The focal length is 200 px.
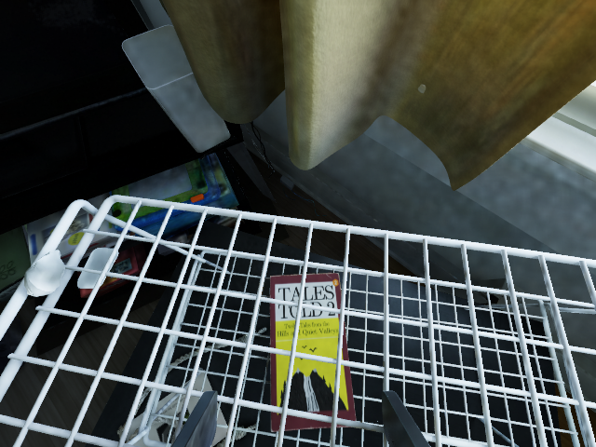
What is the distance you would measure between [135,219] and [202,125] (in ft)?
1.211

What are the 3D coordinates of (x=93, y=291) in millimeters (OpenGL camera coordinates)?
(-133, -45, -129)

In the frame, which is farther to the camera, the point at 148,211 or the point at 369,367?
the point at 148,211

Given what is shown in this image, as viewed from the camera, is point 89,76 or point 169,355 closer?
point 169,355

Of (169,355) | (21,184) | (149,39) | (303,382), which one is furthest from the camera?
(21,184)

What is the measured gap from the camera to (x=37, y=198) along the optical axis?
47.4cm

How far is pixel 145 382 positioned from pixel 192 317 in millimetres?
415

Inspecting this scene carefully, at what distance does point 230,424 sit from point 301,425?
7.91 inches

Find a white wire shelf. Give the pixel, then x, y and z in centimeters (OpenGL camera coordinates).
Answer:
(92, 275), at (-13.9, -3.5, -13.5)

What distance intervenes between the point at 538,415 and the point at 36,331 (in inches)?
11.64

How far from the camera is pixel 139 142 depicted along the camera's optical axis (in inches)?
20.87

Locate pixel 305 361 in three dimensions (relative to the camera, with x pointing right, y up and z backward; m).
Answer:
(0.011, -0.184, -0.263)

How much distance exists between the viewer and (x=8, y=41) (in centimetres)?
34.4

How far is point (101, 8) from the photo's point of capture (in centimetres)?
35.9

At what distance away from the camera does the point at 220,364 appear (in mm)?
437

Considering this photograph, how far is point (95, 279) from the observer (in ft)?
0.438

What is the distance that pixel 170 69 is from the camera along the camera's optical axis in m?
0.357

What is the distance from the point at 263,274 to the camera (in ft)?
0.430
